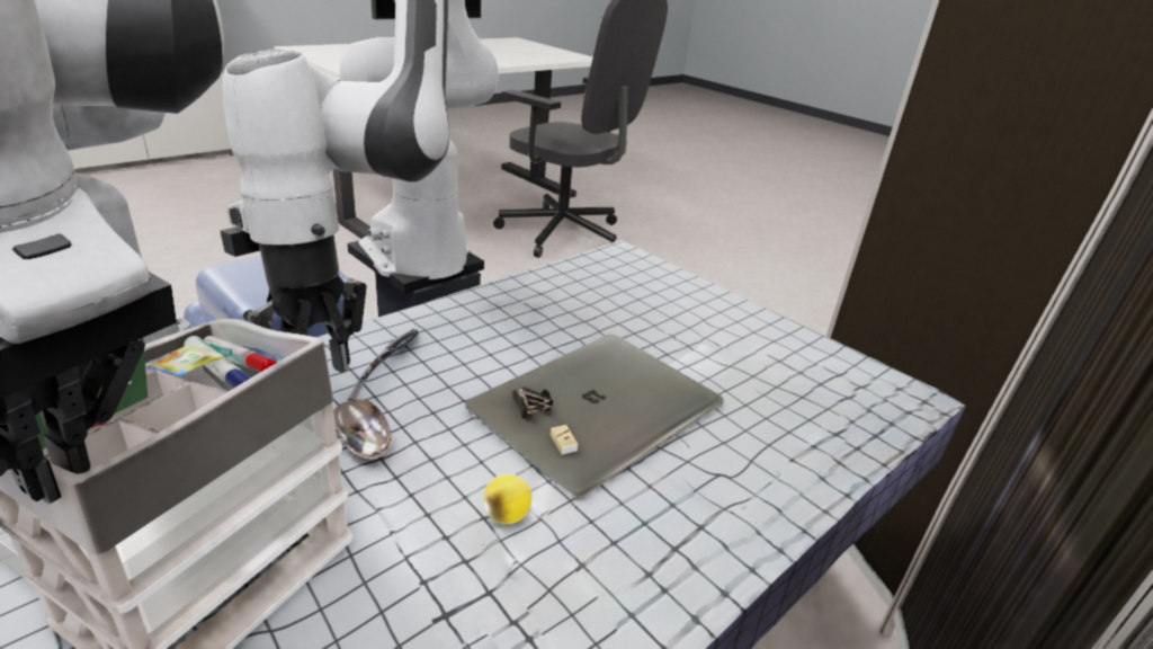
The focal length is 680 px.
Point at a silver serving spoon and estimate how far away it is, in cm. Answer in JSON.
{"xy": [359, 429], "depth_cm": 84.9}
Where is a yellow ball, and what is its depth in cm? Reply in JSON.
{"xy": [499, 499], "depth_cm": 71.3}
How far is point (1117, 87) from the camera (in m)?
0.972
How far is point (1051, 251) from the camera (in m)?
1.085
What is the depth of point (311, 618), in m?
0.622
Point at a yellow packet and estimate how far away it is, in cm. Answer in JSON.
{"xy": [171, 362], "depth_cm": 56.4}
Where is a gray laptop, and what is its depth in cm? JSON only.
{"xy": [602, 393], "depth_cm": 94.1}
